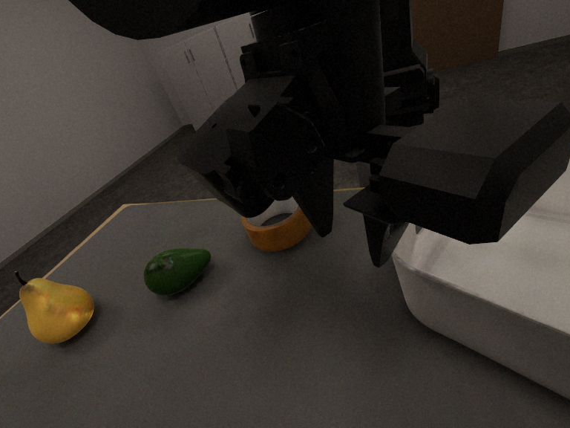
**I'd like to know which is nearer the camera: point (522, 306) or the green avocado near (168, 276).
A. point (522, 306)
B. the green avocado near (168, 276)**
A.

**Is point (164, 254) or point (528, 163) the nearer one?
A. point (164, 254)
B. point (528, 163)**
B.

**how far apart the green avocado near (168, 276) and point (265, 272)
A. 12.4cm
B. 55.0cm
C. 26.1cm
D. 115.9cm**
A.

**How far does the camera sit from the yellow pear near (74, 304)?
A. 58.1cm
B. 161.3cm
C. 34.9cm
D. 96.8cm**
C.

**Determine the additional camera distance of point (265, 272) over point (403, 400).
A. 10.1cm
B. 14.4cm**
B.

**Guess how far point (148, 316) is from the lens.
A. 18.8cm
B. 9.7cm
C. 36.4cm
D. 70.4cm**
C.

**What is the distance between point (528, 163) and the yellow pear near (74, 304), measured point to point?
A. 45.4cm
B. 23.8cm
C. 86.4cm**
A.

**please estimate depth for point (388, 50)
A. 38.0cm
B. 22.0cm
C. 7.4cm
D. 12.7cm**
A.

